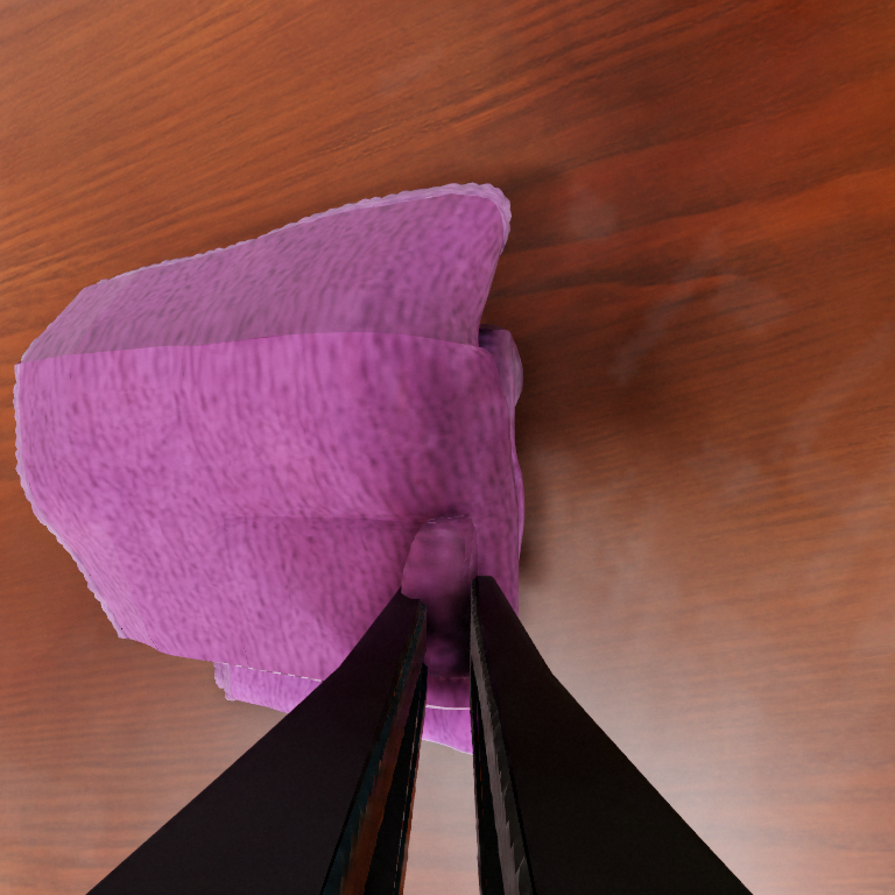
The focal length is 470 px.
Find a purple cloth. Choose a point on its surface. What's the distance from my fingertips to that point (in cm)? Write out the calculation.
Where the fingertips would meet: at (450, 599), depth ≈ 9.6 cm
Purple cloth: at (332, 479), depth ≈ 10.0 cm
Forward = object depth - fingertip depth = 10.0 - 9.6 = 0.4 cm
Right of the fingertips ≈ -2.5 cm
Down from the fingertips ≈ -2.4 cm
Total distance = √(forward² + right² + down²) = √(0.4² + (-2.5)² + (-2.4)²) = 3.5 cm
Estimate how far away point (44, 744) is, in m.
0.21
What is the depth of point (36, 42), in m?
0.21
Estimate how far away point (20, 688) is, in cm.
21.0
